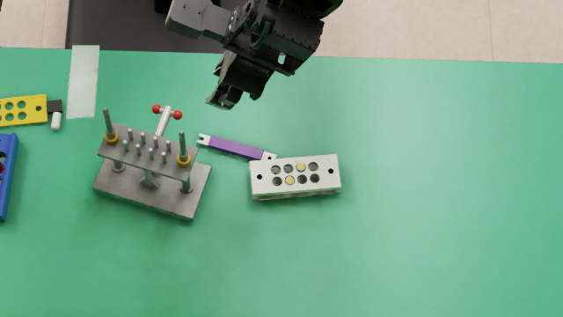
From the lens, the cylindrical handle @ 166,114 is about 1.78 m away.
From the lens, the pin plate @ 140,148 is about 1.70 m away.
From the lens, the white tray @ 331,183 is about 1.83 m away.
